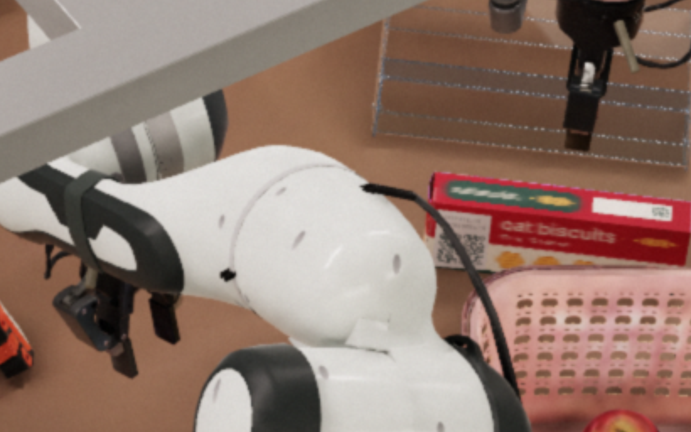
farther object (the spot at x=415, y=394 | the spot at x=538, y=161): the spot at x=538, y=161
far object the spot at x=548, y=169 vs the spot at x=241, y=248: the spot at x=548, y=169
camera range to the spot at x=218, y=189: 2.07 metres
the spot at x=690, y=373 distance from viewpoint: 2.90 metres
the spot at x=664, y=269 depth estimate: 2.75 metres
